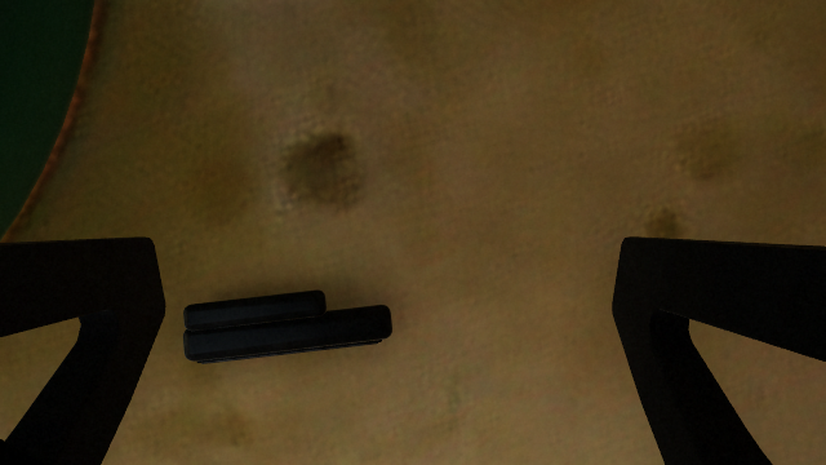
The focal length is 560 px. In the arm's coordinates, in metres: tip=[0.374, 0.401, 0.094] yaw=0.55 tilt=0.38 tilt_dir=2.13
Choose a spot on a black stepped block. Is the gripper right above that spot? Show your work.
Black stepped block: at (319, 332)
Spot straight below the gripper: (395, 259)
Gap right in the picture ≈ -0.017 m
Gap up in the picture ≈ -0.016 m
Picture right, in the arm's axes = (cos(yaw), sin(yaw)) = (cos(0.55), sin(0.55)) = (0.853, 0.523)
Picture up, in the arm's axes = (-sin(yaw), cos(yaw)) = (-0.523, 0.853)
Move = gap right × picture right + gap up × picture up = -0.017 × (0.853, 0.523) + (-0.016) × (-0.523, 0.853) = (-0.006, -0.023) m
Goal = tip + move = (0.374, 0.401) + (-0.006, -0.023) = (0.368, 0.378) m
Length of the move = √((-0.006)² + (-0.023)²) = 0.024 m
Lined up (within 0.02 m)? 0.024 ≥ 0.02, so no
